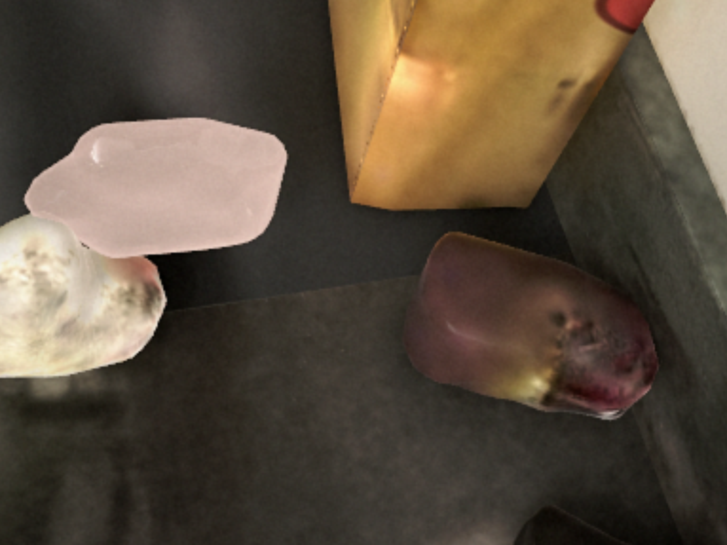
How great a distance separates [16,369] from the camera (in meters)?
0.611

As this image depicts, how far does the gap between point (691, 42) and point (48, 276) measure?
0.278 metres

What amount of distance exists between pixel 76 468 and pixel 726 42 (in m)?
0.309

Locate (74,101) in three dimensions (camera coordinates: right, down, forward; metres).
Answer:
(-0.130, -0.077, 0.715)

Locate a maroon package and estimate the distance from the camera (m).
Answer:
(562, 318), 0.642 m

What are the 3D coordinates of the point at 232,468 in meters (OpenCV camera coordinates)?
(-0.053, 0.080, 0.644)

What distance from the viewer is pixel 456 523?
65.3cm

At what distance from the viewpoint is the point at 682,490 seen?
66.3cm

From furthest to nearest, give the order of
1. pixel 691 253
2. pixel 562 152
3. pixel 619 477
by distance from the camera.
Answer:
pixel 562 152 > pixel 619 477 > pixel 691 253

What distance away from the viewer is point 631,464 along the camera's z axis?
2.246 ft

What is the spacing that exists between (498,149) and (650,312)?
98 mm

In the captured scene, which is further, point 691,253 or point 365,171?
point 365,171

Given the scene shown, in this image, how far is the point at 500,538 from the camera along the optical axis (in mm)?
654

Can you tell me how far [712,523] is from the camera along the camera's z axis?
0.643 m

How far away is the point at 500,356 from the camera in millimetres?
640

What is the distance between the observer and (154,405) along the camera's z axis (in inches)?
25.61

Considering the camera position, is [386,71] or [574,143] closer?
[386,71]

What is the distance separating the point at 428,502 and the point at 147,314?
13.9 cm
